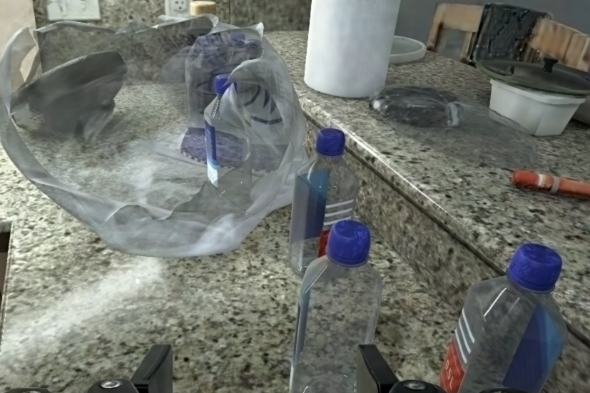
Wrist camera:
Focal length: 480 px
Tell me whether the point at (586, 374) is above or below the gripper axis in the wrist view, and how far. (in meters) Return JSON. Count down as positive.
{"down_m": 0.088}
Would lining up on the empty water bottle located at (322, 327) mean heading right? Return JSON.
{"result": true}
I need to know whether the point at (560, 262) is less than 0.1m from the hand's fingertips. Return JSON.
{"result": false}
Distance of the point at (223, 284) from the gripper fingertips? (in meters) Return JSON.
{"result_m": 0.401}
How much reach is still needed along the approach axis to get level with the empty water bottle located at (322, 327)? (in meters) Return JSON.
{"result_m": 0.189}
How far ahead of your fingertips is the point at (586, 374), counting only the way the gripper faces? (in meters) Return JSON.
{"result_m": 0.229}
